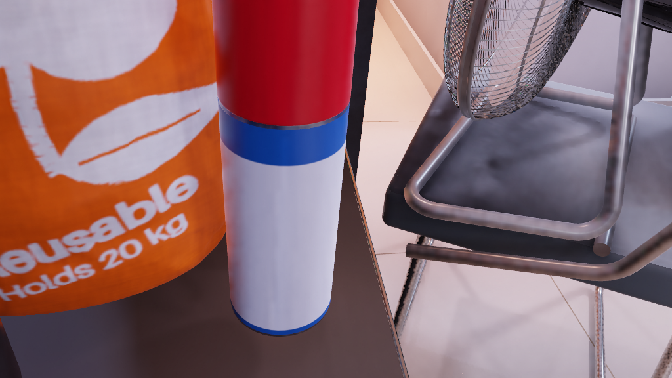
Out of the wire fan seen at (514,33) and pixel (415,22), the one further from the camera is pixel (415,22).
Comparing how far pixel (322,132) and pixel (316,0) are from the camera, the nearer is pixel (316,0).
Of pixel (525,249) and pixel (207,50), the more remote from the camera is pixel (525,249).
